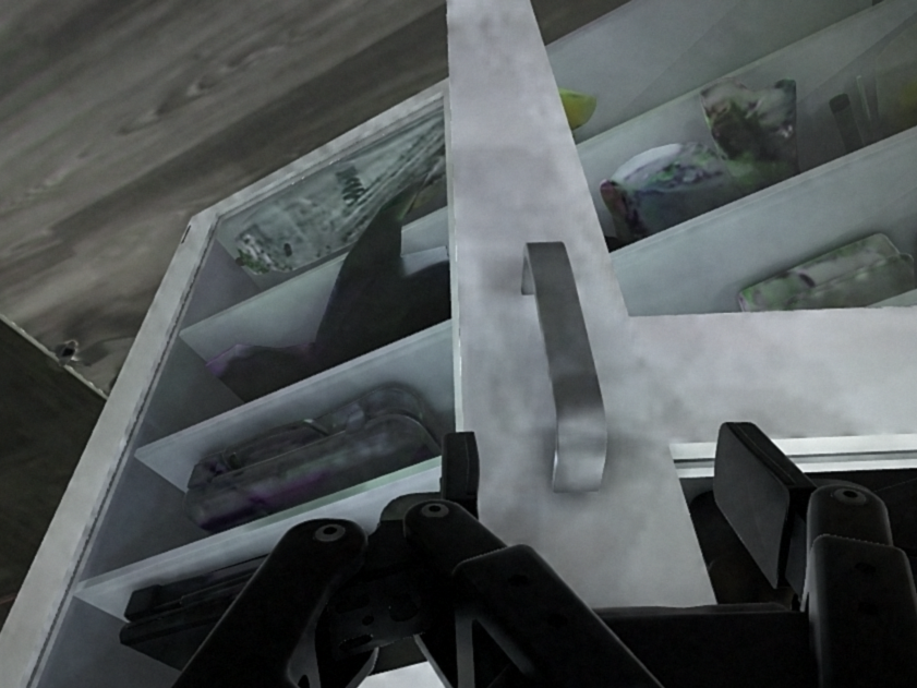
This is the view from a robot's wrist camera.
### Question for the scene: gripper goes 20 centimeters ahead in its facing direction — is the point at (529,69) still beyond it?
Yes

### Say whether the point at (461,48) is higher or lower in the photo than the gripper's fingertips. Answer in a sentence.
In the photo, the point at (461,48) appears higher than the gripper's fingertips.

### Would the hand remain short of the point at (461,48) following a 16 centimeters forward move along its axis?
Yes

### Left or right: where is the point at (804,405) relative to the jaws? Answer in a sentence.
Pretty sure it's right.

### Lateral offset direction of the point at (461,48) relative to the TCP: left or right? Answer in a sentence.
Pretty sure it's left.

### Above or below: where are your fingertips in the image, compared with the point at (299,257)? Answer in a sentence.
In the image, the fingertips are below the point at (299,257).

